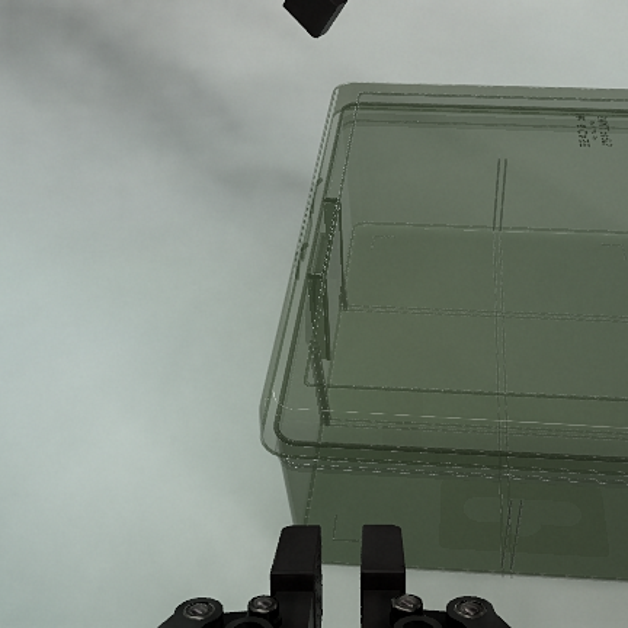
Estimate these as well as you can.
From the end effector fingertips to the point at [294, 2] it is 22.7 centimeters.
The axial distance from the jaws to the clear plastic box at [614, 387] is 4.1 centimeters.
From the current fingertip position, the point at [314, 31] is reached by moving 1.6 centimeters to the left, 9.7 centimeters up and 19.8 centimeters forward.
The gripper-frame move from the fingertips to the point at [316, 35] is 1.6 centimeters to the left, 9.6 centimeters up and 19.9 centimeters forward.
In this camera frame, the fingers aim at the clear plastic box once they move up.
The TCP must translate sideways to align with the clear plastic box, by 5.9 centimeters to the right.
